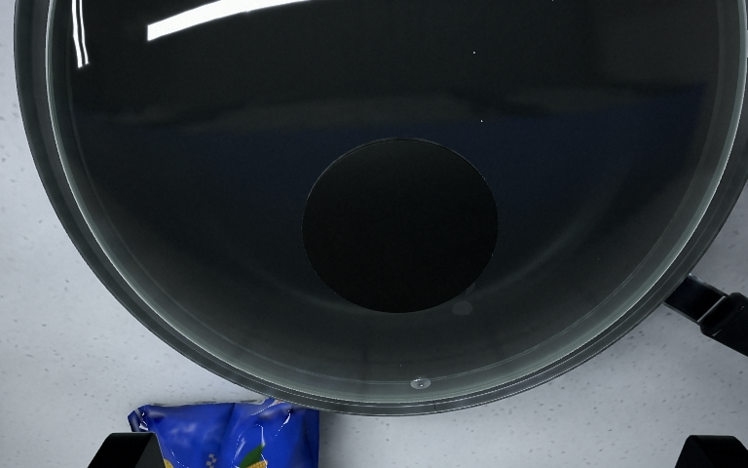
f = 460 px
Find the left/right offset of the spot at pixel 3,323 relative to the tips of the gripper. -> 25.1 cm to the left.
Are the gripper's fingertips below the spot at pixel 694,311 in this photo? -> Yep.
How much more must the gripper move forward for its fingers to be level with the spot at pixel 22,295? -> Roughly 17.8 cm.
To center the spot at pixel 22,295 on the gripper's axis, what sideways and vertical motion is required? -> In the end effector's frame, pointing the fingers straight at the spot at pixel 22,295 calls for a shift of 23.0 cm to the left and 9.1 cm down.
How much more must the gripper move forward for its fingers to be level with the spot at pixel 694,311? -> It's 11.4 cm.
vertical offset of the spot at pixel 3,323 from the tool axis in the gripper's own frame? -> The up/down move of the end effector in its own frame that lines it up with the spot at pixel 3,323 is 11.3 cm down.
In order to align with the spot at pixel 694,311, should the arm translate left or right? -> Right, judging by the image.
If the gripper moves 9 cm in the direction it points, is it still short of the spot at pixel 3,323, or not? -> Yep.
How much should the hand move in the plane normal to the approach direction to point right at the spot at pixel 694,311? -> Move 14.5 cm to the right and 5.7 cm down.
